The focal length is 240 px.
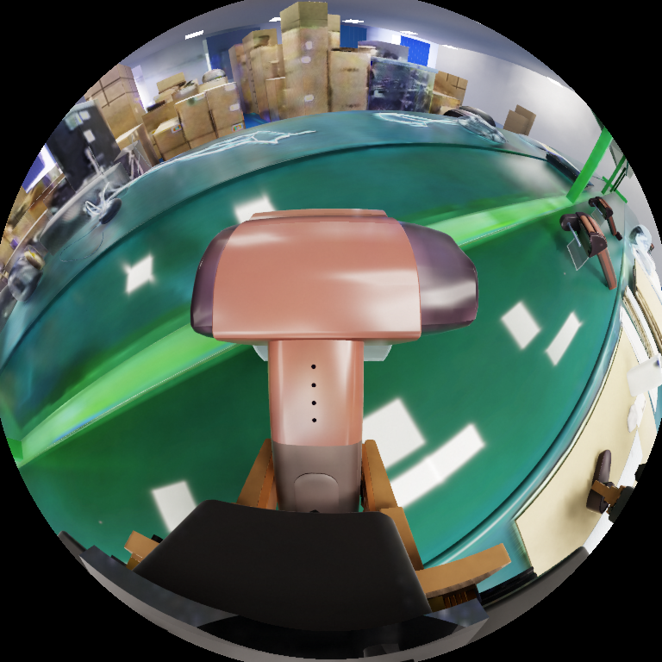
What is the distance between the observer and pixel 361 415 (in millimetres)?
69

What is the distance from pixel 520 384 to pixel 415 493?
0.608 ft

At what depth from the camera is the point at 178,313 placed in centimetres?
28.6

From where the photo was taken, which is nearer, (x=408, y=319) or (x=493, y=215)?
(x=408, y=319)

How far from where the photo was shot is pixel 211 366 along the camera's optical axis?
0.241 metres

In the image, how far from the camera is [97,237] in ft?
1.248

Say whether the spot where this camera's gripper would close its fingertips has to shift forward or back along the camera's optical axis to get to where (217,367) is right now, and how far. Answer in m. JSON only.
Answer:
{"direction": "forward", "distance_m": 0.152}

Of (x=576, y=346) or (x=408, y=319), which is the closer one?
(x=408, y=319)

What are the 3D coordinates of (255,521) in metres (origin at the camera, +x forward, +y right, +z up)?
(0.018, -0.008, -0.020)

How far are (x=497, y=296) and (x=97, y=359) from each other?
63.8 centimetres

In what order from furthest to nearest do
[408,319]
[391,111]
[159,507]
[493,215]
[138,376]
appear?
[391,111] → [493,215] → [138,376] → [159,507] → [408,319]

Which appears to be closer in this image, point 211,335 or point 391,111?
point 211,335

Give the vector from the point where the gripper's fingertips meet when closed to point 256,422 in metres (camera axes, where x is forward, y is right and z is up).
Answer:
(0.127, -0.070, -0.041)

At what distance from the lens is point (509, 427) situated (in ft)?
0.668

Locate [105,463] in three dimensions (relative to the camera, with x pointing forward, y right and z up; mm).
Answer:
(177, -306, -179)

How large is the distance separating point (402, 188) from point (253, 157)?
0.379 meters

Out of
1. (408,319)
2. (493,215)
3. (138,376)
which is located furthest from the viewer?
(493,215)

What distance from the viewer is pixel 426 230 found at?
81mm

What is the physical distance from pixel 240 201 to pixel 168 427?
41.2cm

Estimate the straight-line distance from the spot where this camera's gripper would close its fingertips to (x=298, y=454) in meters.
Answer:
0.028

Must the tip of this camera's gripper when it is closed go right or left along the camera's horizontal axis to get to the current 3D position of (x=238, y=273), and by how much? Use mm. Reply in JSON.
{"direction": "left", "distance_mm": 23}

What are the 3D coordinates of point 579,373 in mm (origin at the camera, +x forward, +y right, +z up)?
(222, 400, -69)

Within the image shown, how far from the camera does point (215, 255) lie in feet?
0.232

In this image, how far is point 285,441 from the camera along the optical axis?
2.57 inches

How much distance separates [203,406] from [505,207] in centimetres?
67.0

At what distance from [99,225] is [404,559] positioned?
875 mm

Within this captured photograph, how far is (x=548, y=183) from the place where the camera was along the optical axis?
22.64 inches
